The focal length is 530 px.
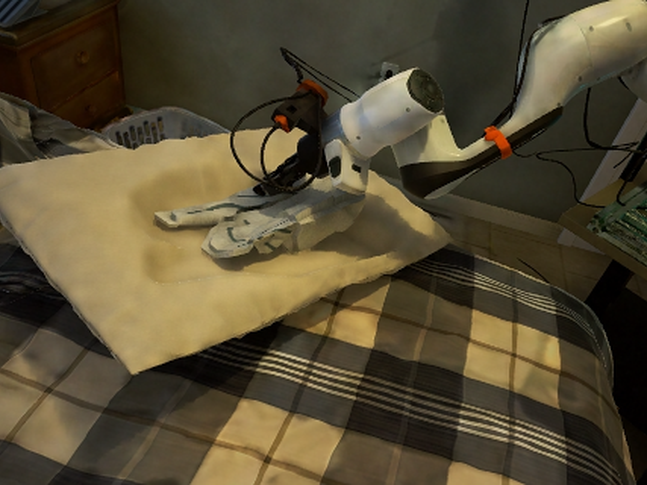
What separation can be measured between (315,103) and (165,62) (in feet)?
5.626

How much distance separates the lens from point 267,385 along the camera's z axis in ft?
2.517

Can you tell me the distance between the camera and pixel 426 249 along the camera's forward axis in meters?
0.975

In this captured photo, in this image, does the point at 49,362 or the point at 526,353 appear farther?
the point at 526,353

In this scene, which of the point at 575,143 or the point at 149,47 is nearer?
the point at 575,143

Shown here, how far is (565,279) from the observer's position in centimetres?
214.9

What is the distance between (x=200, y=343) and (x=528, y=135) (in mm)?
547

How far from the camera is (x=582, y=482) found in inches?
28.20

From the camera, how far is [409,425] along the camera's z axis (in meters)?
0.753

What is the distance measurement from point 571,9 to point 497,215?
87.6 centimetres

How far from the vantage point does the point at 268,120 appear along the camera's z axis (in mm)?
2354

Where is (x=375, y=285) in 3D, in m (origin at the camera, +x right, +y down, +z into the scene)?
(0.091, 0.076, 0.937)

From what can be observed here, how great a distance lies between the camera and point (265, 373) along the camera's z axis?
78.3 cm

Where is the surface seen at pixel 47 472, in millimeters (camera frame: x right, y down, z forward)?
(-323, 269, 635)

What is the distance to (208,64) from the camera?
7.429ft

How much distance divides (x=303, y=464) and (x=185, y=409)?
0.172m

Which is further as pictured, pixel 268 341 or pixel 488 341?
pixel 488 341
